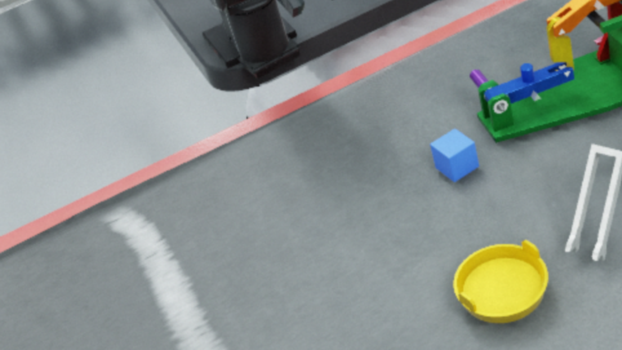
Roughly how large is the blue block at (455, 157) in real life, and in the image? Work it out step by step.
Real span ≈ 4.9 cm
Edges: (442, 135), (466, 174)
Span in the image = √((466 - 442)² + (174 - 135)²) = 46 px
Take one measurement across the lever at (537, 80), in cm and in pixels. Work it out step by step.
Real span ≈ 8.8 cm
Edges: (496, 85), (574, 77)
Span in the image = √((574 - 496)² + (85 - 77)²) = 78 px
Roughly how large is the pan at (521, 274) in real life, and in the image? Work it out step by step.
Real span ≈ 8.8 cm
Edges: (460, 302), (544, 263)
Span in the image = √((544 - 460)² + (302 - 263)²) = 93 px
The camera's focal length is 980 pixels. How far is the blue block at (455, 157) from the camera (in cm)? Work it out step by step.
Depth = focal length × real span / span in the image = 980 × 4.9 / 46 = 104.4 cm
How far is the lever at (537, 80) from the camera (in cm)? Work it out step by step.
Depth = focal length × real span / span in the image = 980 × 8.8 / 78 = 110.6 cm
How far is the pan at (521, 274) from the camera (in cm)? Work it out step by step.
Depth = focal length × real span / span in the image = 980 × 8.8 / 93 = 92.7 cm
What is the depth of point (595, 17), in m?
1.064
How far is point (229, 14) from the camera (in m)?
1.327
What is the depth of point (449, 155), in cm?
103.5
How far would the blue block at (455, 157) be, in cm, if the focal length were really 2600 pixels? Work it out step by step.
Depth = focal length × real span / span in the image = 2600 × 4.9 / 46 = 277.0 cm
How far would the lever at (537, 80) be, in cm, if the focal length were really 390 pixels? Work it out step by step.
Depth = focal length × real span / span in the image = 390 × 8.8 / 78 = 44.0 cm
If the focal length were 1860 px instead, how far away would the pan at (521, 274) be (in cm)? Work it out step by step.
Depth = focal length × real span / span in the image = 1860 × 8.8 / 93 = 176.0 cm
